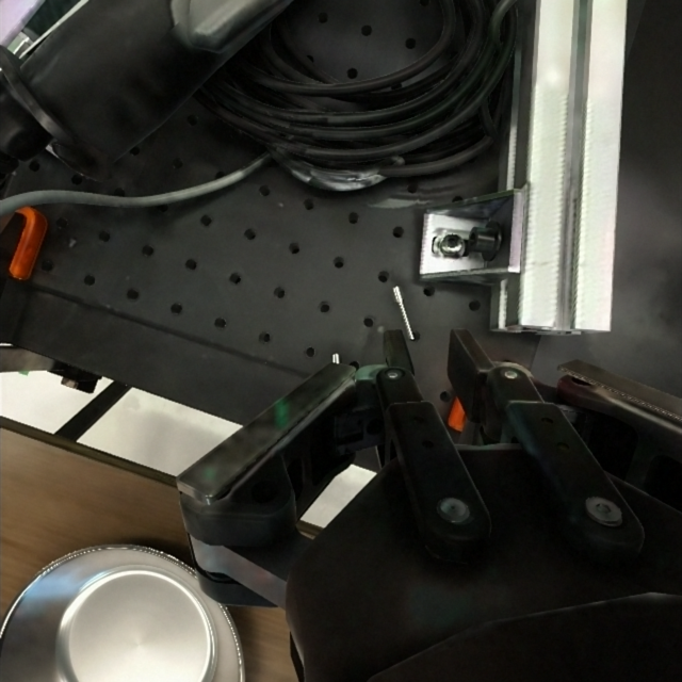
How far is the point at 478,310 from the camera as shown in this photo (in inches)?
8.48

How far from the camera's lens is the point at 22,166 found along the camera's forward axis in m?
0.225

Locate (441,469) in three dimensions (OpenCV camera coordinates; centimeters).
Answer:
(2.0, 2.5, 8.0)

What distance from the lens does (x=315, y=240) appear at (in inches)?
8.63

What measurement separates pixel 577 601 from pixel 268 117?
0.209 metres

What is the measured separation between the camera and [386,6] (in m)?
0.223

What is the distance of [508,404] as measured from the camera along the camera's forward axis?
0.107 meters

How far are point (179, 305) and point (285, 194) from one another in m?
0.085

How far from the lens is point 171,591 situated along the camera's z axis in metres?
0.238

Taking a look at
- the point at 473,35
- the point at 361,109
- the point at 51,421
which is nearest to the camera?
the point at 473,35

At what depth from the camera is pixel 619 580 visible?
65 mm

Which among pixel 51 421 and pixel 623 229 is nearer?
pixel 623 229

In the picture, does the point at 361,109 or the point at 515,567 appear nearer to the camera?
the point at 515,567

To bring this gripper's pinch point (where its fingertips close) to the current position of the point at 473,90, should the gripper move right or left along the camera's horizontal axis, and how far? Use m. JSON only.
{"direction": "right", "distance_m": 0.031}

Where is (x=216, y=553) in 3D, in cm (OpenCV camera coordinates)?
(-2.5, 4.3, 8.2)

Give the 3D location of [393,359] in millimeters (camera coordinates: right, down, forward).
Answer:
(18, 6, 139)

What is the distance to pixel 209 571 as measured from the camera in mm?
85

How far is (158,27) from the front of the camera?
0.519 ft

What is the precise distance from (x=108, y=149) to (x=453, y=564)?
19.9cm

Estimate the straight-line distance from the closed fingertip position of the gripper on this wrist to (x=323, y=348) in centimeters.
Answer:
6.5

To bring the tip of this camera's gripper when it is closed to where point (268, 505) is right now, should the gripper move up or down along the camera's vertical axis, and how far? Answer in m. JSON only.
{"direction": "down", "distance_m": 0.029}

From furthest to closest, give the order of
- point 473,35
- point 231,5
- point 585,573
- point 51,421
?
point 51,421 → point 473,35 → point 231,5 → point 585,573

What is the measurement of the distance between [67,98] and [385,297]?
0.522ft

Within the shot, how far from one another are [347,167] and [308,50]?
76mm

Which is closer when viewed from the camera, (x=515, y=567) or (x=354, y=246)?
(x=515, y=567)

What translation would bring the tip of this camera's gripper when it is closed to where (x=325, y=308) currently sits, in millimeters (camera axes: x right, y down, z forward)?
(-44, -21, 60)

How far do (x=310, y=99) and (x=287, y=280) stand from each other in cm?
10.1
